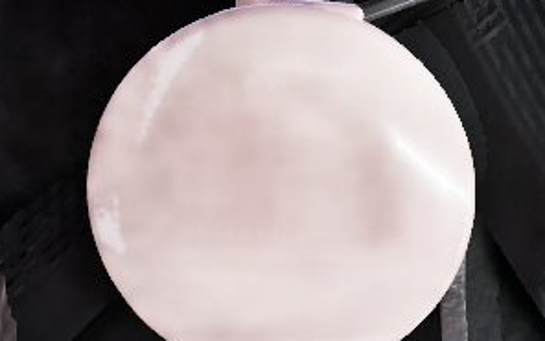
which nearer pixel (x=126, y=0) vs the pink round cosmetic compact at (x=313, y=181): the pink round cosmetic compact at (x=313, y=181)
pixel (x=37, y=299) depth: 0.125 meters
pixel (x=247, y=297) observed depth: 0.117 meters
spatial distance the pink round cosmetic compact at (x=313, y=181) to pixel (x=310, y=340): 0.025 meters
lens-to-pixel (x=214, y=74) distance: 0.109 meters
